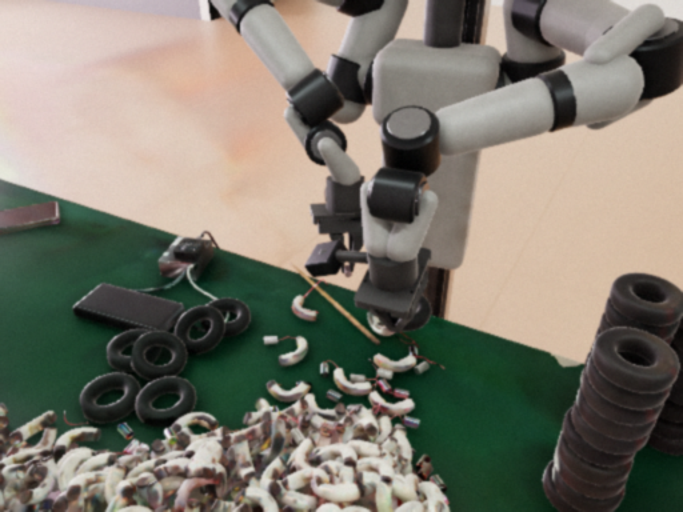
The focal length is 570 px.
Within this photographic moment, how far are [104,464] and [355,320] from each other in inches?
15.04

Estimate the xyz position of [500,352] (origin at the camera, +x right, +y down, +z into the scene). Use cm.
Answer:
(22.2, 13.5, 79.1)

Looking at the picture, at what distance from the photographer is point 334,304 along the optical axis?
34.35 inches

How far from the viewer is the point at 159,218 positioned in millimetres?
2570

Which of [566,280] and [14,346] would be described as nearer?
[14,346]

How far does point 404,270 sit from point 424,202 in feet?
0.266

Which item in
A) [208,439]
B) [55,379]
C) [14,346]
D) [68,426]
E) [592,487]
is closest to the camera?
[592,487]

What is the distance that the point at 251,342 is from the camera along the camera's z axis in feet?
2.656

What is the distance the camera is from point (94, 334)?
0.824 meters

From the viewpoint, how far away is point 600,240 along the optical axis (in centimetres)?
240.6

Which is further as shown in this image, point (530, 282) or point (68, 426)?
point (530, 282)

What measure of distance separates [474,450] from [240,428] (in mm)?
277

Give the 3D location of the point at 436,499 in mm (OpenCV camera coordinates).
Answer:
(92, 234, 546)

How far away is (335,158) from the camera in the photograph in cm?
76.5

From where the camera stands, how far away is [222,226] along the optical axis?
8.237 ft

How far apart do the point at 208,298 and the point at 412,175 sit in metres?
0.437

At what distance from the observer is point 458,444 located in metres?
0.664
